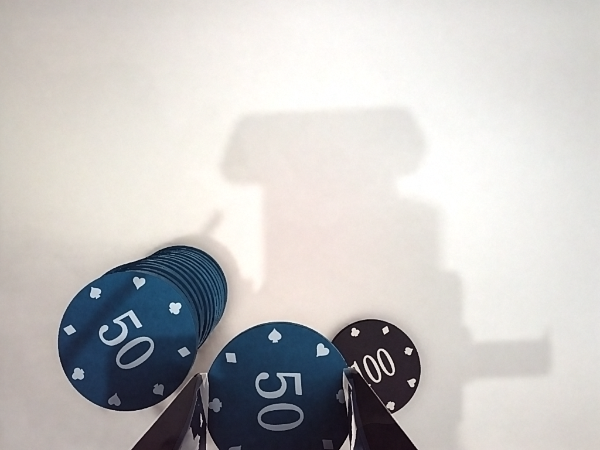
Q1. Along the viewing direction, how far away is the blue chip at column 197, row 262? Answer in a sentence.
A1. Its depth is about 0.150 metres.

Q2. Estimate how far from the lens point column 473, row 31 is. Tell me briefly.
A2. Looks like 0.171 metres.

Q3. Quick one: depth of point column 63, row 209? Answer in a sentence.
A3. It's about 0.168 metres away.

Q4. Where along the depth axis is point column 93, row 48, counting from the camera? Answer in a sentence.
A4. The camera is 0.171 metres from point column 93, row 48.

Q5. Can you estimate how far the blue chip at column 197, row 262 is from point column 473, row 31? Tell me briefly.
A5. Around 0.150 metres, point to point.

Q6. Measure how far point column 93, row 48 and point column 309, row 238 are from each other. Answer in a sentence.
A6. I'd say 0.122 metres.

Q7. what is distance of point column 45, row 300 to the camera
Answer in a sentence.
A7. It's 0.166 metres away.

